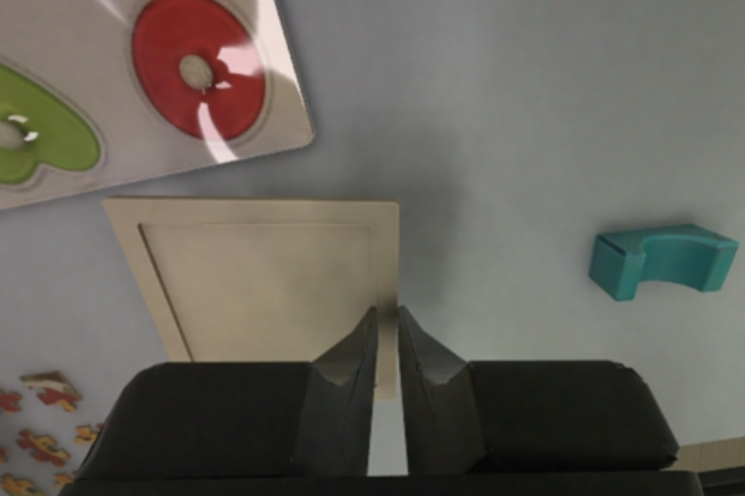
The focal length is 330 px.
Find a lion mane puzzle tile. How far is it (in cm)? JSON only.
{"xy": [54, 389], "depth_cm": 25.0}
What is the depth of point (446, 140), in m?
0.177
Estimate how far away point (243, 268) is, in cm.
14.0
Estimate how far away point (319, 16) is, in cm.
15.0
